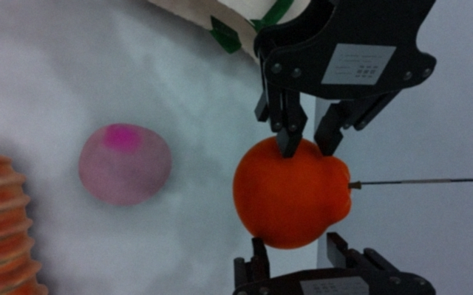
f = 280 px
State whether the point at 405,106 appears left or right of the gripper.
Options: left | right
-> right
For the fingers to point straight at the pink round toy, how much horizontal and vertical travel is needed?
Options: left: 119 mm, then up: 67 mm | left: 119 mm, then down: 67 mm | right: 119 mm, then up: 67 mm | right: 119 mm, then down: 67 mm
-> left: 119 mm, then up: 67 mm
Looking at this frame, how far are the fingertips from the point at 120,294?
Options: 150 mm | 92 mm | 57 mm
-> 150 mm
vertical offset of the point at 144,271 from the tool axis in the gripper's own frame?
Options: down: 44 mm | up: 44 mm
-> down: 44 mm
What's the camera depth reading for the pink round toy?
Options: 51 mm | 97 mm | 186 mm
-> 186 mm
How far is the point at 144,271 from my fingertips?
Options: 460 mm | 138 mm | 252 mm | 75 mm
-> 138 mm
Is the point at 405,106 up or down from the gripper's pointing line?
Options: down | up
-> up
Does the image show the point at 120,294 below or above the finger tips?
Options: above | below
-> below
